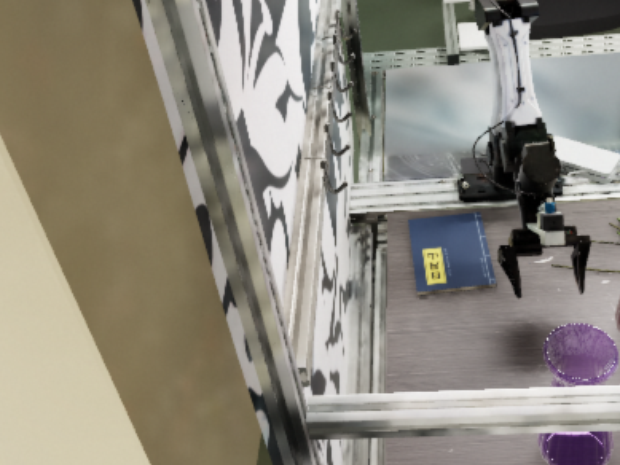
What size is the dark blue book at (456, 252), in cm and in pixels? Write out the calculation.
True size ≈ 13.9 cm
Edge pixels: (412, 257), (489, 249)
Size in pixels = √((489 - 412)² + (257 - 249)²) = 77 px
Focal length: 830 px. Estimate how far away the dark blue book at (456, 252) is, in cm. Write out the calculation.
Depth = focal length × true size / size in pixels = 830 × 13.9 / 77 = 149.8 cm
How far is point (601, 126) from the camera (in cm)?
177.5
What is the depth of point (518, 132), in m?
1.380
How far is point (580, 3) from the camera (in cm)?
278.1
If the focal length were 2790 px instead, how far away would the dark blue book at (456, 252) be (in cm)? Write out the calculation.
Depth = focal length × true size / size in pixels = 2790 × 13.9 / 77 = 503.6 cm
